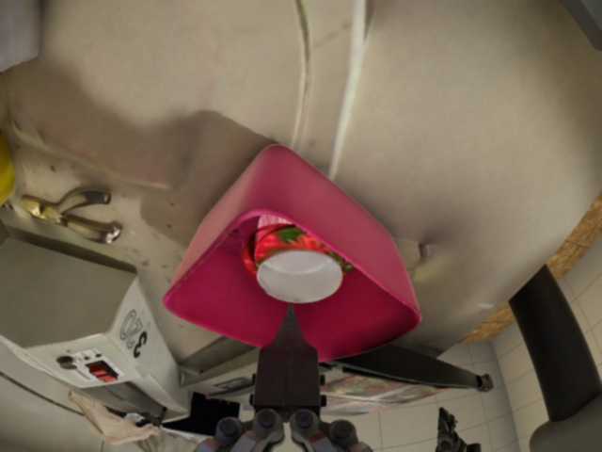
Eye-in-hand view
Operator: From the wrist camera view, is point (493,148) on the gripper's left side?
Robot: no
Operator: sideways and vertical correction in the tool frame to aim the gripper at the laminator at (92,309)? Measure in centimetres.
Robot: Aligning the claw with the laminator at (92,309) in the tool frame takes 16.2 cm to the left and 3.4 cm down.
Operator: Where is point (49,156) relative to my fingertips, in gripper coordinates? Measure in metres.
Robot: In the end effector's own frame, reaching point (49,156) takes a move of 0.180 m to the left, 0.084 m up and 0.039 m forward.
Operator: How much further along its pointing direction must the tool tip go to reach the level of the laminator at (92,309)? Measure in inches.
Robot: It's 0.3 in.
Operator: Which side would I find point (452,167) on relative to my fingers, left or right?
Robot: Confirmed: right.
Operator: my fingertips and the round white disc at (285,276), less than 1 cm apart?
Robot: no
